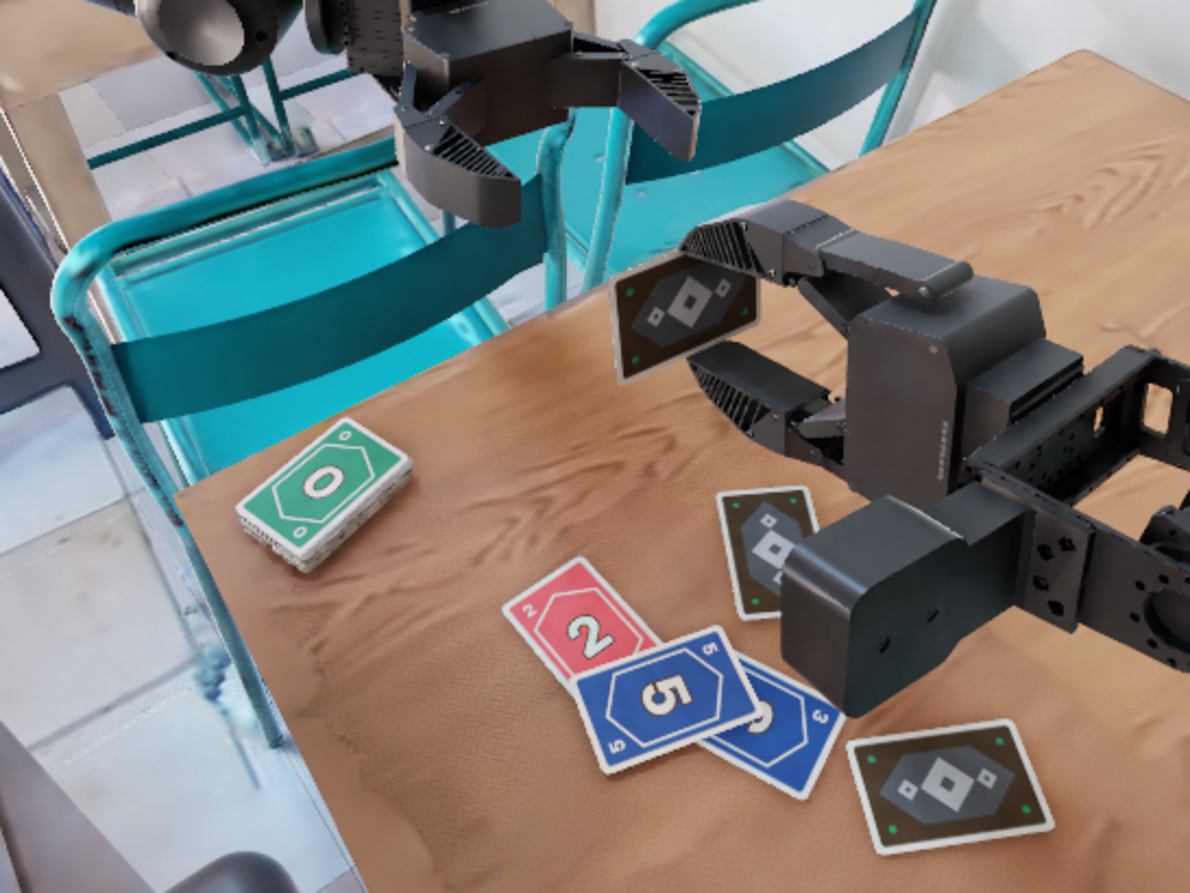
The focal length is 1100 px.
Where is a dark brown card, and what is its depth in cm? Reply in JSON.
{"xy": [960, 806], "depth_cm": 50.4}
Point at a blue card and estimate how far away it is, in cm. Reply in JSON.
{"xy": [613, 706], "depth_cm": 53.7}
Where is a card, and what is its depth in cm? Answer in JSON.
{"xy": [654, 299], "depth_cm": 47.0}
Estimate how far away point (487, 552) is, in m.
0.61
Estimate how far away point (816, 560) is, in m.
0.30
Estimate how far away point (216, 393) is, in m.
0.81
